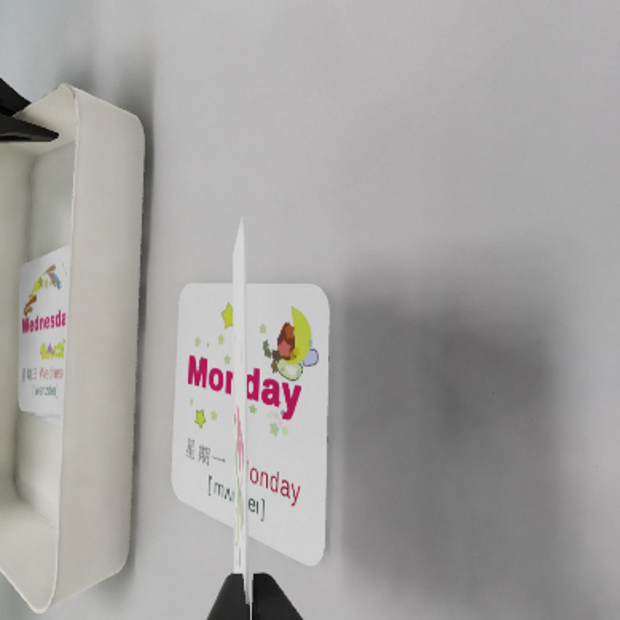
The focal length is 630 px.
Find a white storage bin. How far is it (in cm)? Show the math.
Location: (86, 188)
Endpoints: (37, 613), (57, 86)
Size in the image = √((57 - 37)² + (613 - 86)²) = 527 px
Physical size ≈ 27.6 cm
Depth = focal length · physical size / size in the image = 630 · 27.6 / 527 = 33.0 cm
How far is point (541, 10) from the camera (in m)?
0.17
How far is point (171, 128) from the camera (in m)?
0.33
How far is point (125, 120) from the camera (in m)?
0.34
